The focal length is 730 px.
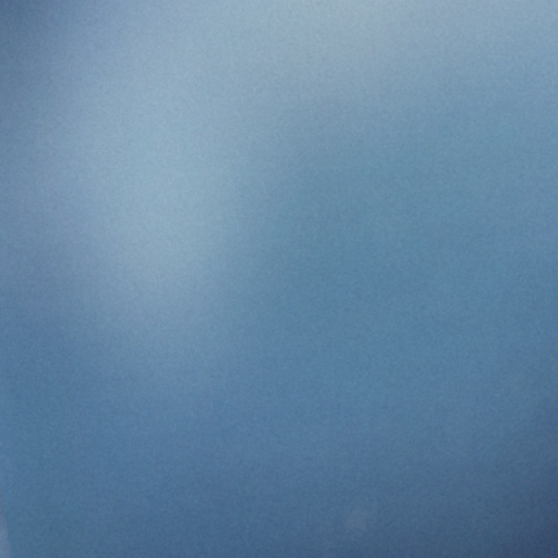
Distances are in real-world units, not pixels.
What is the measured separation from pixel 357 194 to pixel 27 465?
1.54 inches

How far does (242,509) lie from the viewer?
7.0cm

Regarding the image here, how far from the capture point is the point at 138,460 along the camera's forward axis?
0.068 metres

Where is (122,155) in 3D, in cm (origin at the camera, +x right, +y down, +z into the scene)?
(-1.3, -1.0, 6.0)

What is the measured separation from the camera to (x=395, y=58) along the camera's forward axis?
0.193 ft

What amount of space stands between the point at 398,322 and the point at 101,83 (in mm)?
32

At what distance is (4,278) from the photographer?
62mm

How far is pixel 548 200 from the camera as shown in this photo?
0.063 m

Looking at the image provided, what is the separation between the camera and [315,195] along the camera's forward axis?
62mm

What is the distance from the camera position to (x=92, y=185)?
6.0cm

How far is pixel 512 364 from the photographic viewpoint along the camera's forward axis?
0.220 feet

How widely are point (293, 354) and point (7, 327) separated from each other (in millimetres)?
25

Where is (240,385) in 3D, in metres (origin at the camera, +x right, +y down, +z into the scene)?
(-0.003, 0.010, 0.066)

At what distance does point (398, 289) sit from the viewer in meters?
0.064

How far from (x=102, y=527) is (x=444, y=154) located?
0.154ft

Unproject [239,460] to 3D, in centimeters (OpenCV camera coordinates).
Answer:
(-0.4, 1.7, 6.8)
